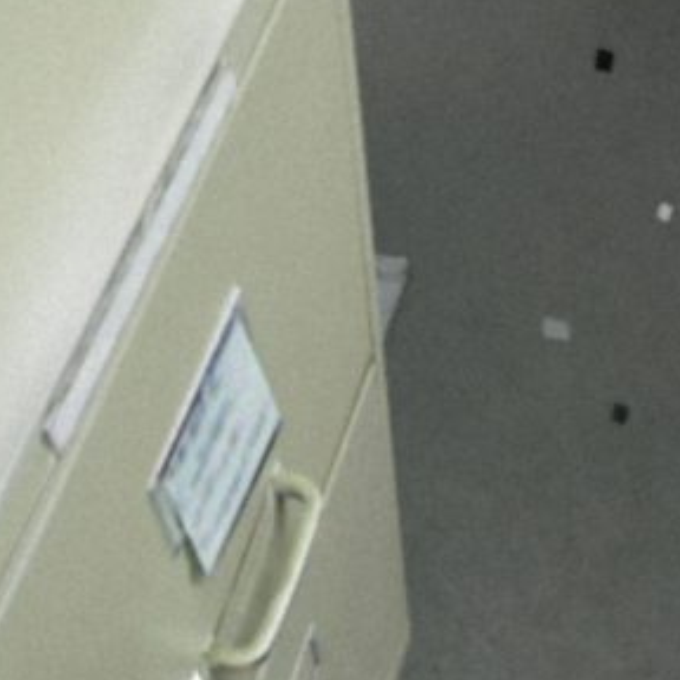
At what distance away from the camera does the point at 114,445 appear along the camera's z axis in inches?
18.59

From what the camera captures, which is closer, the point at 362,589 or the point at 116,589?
the point at 116,589

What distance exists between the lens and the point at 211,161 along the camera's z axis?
1.651 feet

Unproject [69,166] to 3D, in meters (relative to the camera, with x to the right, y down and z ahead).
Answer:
(-0.084, -0.053, 0.470)

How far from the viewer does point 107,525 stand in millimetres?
481

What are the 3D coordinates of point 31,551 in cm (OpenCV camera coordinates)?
(-8.8, 6.0, 42.8)

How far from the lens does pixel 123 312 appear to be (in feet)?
1.499

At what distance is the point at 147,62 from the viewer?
0.492 m

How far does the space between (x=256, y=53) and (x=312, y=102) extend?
0.077m

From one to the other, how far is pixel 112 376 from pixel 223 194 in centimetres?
9.2

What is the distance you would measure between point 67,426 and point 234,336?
0.436ft

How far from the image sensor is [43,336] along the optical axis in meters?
0.435

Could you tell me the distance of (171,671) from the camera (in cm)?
58.5

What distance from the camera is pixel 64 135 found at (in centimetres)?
47.7

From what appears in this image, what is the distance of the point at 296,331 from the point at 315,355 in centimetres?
4.4
